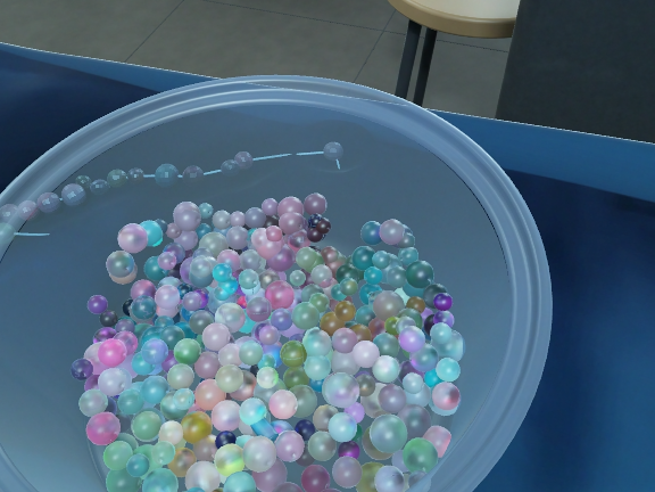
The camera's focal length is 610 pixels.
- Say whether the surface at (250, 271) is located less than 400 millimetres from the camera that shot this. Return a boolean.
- True
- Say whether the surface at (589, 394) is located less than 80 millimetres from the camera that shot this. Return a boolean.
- False
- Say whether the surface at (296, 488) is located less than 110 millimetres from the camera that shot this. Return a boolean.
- False
